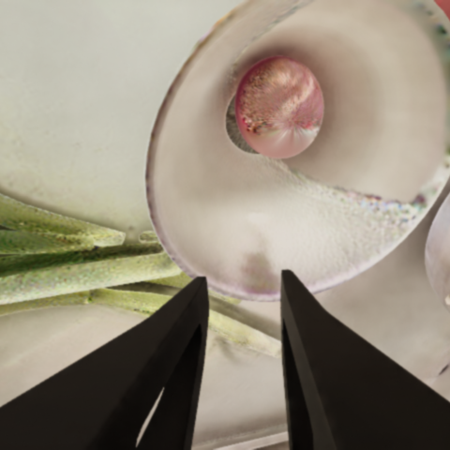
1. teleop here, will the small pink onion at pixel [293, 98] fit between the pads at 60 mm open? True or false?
True
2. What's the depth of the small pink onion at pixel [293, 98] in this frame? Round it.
6 in
